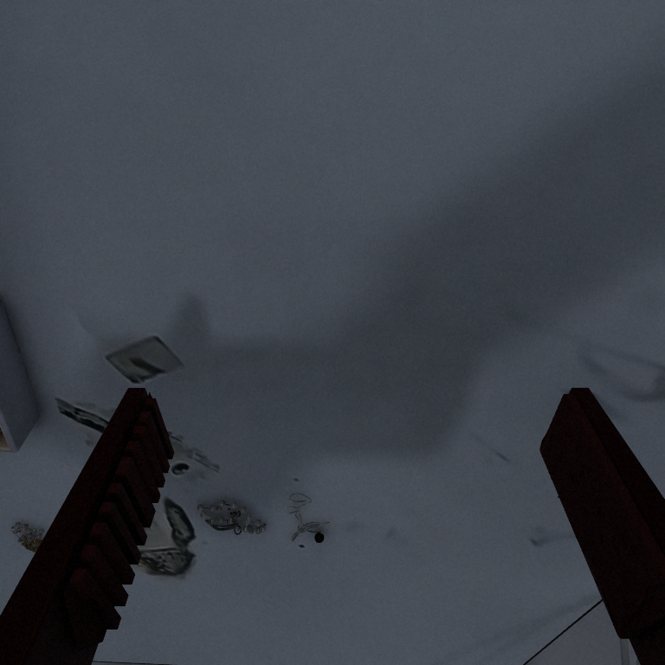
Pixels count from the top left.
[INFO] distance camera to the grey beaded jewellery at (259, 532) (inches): 12
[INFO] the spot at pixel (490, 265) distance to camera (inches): 7
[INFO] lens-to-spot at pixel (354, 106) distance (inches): 6
